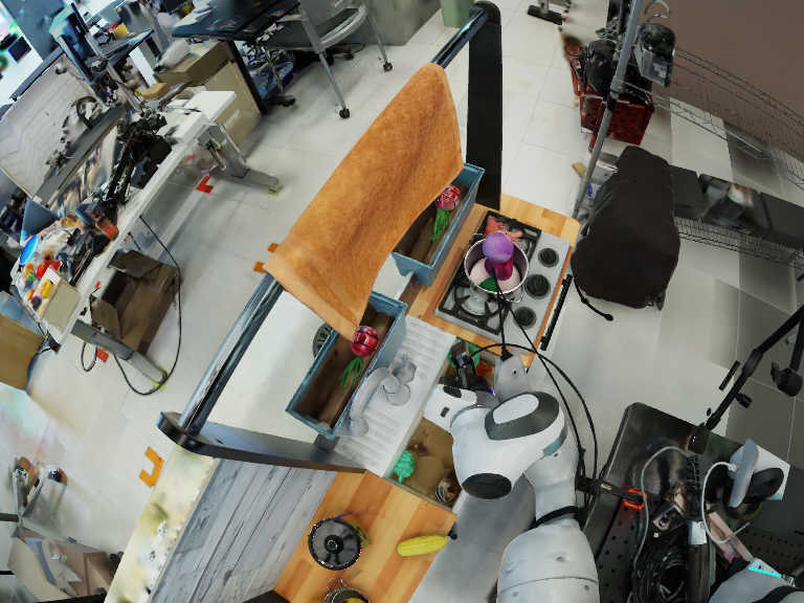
Q: From this photo, how wide is the purple ball at pixel (499, 253)?
A: Approx. 6.0 centimeters.
Q: What's the distance from my viewpoint to the purple ball at pixel (499, 253)?
A: Approx. 73.7 centimeters.
Q: Guess how far the pan lid at pixel (329, 536) is from the lens.
A: Approx. 59.7 centimeters.
Q: Given the orange towel and the red toy at pixel (360, 343), return the one farther from the camera.
A: The red toy.
